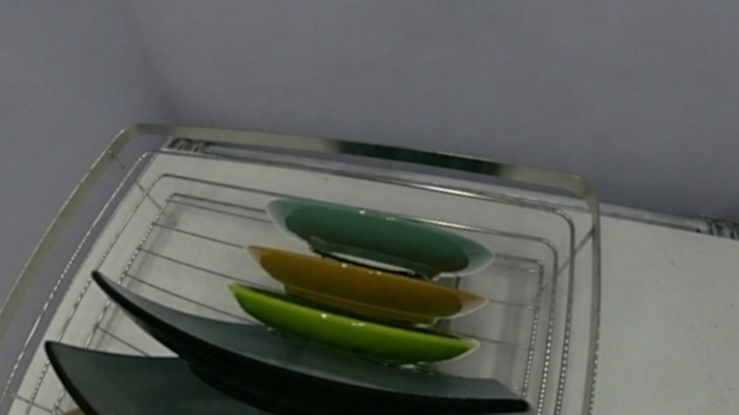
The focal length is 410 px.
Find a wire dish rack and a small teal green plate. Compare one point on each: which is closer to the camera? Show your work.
Wire dish rack: at (12, 301), depth ≈ 23.3 cm
Small teal green plate: at (410, 241), depth ≈ 20.2 cm
Depths: 20.2 < 23.3
Closer: small teal green plate
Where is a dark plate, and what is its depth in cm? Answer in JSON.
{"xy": [211, 355], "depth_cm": 10.0}
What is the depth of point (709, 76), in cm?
24.7
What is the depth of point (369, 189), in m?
0.402
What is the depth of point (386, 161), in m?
0.463
